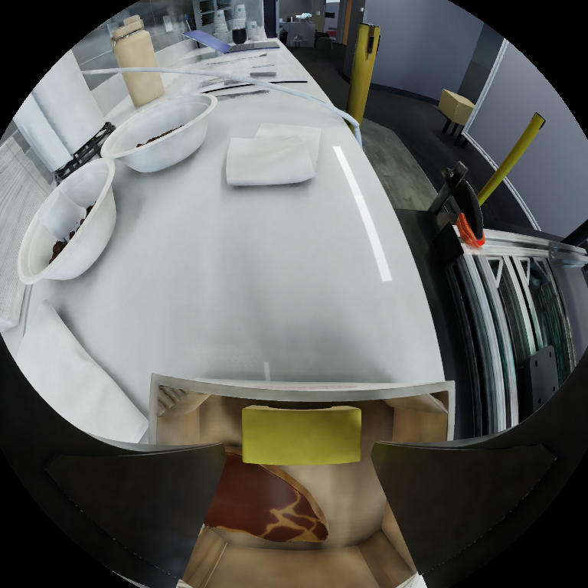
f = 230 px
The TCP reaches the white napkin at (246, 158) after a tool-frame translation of 2.0 inches left, 7.4 inches up and 5.5 inches forward.
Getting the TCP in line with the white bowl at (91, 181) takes 9.4 inches left and 7.5 inches up.
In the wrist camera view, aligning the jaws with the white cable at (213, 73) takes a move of 4.5 inches left and 14.1 inches up.
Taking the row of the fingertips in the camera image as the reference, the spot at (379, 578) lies below it.
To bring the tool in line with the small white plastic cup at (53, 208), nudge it left.
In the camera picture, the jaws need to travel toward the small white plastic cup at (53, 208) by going up.
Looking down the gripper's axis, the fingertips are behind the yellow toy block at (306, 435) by 0.3 inches.
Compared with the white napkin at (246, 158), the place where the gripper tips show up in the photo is lower.
